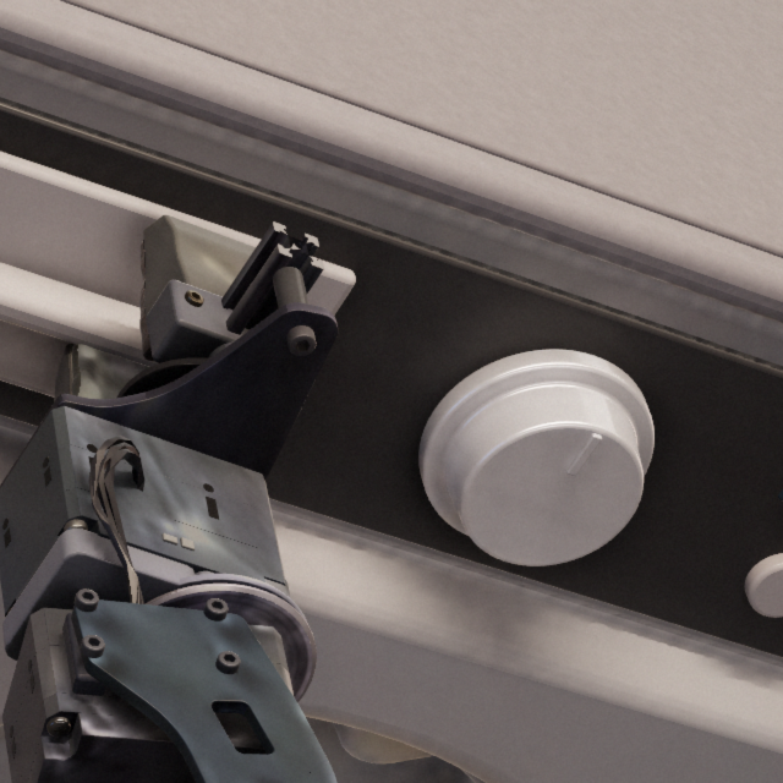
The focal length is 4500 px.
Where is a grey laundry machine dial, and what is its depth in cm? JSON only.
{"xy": [536, 477], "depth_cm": 93.0}
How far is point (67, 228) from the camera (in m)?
0.887
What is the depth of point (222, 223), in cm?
89.8
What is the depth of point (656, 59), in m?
0.985
